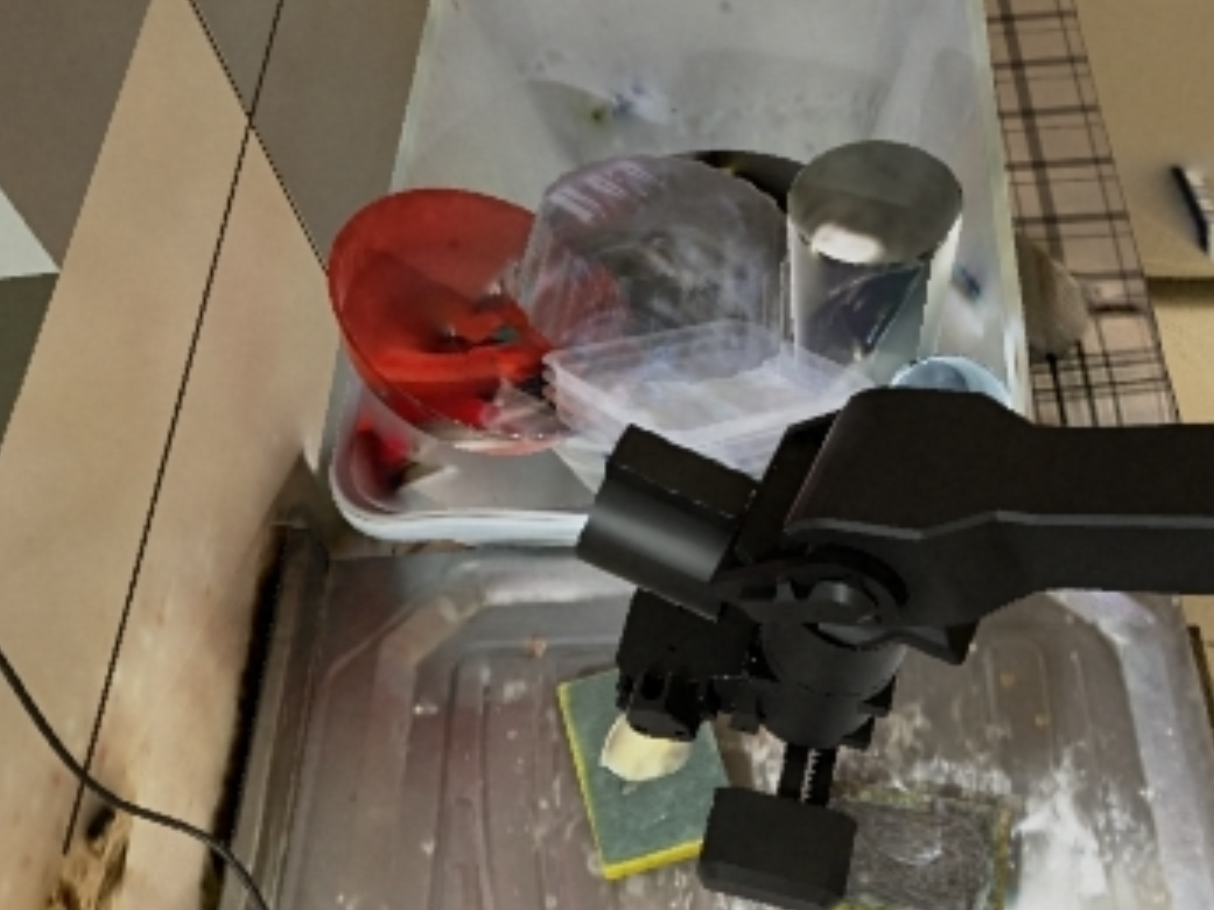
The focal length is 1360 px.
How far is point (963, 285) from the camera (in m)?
0.838
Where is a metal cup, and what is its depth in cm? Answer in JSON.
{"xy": [883, 201], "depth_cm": 79.1}
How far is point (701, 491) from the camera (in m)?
0.489
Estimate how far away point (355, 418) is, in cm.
79.3
